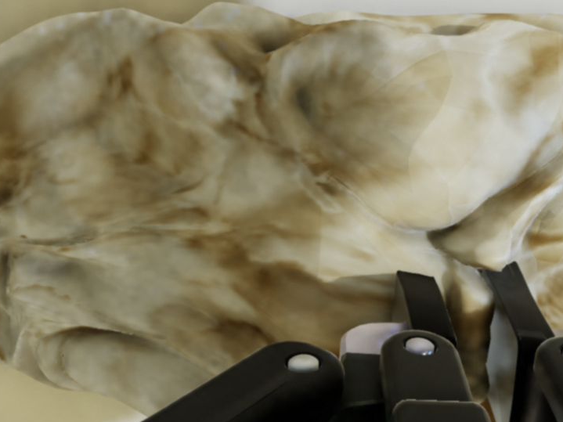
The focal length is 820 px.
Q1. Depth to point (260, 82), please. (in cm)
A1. approximately 17.2cm

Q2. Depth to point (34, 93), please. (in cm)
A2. approximately 18.1cm

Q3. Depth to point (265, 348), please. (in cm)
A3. approximately 12.5cm

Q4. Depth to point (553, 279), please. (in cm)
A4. approximately 18.0cm

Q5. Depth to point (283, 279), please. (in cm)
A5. approximately 17.6cm

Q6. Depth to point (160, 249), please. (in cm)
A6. approximately 19.5cm

